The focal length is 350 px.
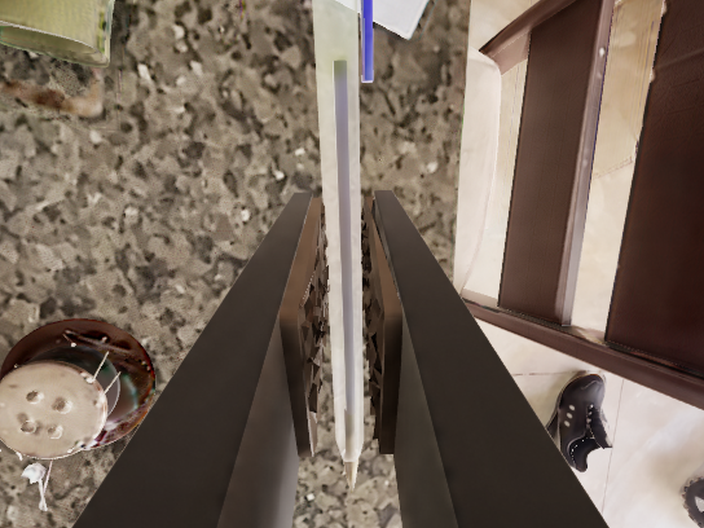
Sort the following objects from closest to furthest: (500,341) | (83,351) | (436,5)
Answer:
(83,351) < (436,5) < (500,341)

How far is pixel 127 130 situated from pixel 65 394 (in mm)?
130

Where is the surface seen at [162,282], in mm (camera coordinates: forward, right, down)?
(190, -102, 11)

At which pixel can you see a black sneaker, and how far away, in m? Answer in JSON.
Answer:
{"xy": [584, 394], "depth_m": 1.061}

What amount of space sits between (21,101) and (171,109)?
0.220 feet

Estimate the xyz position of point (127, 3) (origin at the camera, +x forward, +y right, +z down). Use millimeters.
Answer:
(176, -108, -125)

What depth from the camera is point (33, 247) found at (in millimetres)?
179

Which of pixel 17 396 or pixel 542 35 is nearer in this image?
pixel 17 396

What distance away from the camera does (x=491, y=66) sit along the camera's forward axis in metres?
0.50

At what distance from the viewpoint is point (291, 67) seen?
0.628 feet

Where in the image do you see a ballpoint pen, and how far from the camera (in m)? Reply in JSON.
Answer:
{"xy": [337, 139], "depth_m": 0.069}

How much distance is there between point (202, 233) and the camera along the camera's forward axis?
0.19 metres

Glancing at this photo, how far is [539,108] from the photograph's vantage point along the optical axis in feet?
1.36

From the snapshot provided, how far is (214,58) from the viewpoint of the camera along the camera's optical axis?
0.607 ft

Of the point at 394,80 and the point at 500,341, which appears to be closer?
the point at 394,80

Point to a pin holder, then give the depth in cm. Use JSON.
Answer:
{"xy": [109, 391], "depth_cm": 17.5}

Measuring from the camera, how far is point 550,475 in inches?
0.82

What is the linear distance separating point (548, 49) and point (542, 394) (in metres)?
1.02

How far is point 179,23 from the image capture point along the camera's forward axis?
18.1 cm

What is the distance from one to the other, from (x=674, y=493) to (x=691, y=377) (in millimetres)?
1522
